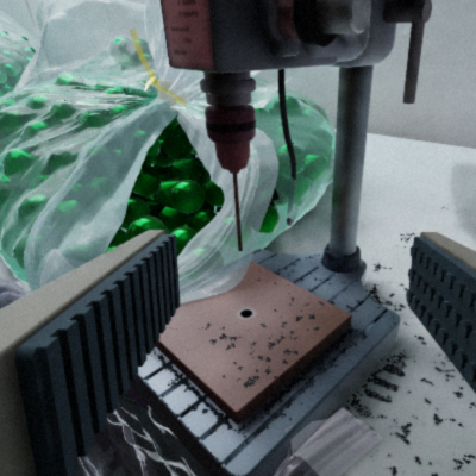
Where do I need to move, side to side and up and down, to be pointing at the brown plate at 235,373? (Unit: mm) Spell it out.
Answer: Left thirty-two millimetres, then down one hundred four millimetres
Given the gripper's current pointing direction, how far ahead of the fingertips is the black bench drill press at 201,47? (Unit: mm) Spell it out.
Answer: Ninety-two millimetres
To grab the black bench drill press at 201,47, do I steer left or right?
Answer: Left
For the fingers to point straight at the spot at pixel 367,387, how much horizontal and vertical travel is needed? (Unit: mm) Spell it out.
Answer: Right fifty-five millimetres, then down one hundred thirty-three millimetres
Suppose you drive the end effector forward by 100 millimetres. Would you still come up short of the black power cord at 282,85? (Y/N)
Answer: Y
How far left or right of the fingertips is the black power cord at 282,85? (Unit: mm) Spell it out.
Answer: Left two millimetres
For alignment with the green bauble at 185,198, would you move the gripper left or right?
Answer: Left
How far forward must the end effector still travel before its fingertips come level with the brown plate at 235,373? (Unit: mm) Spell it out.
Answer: One hundred five millimetres
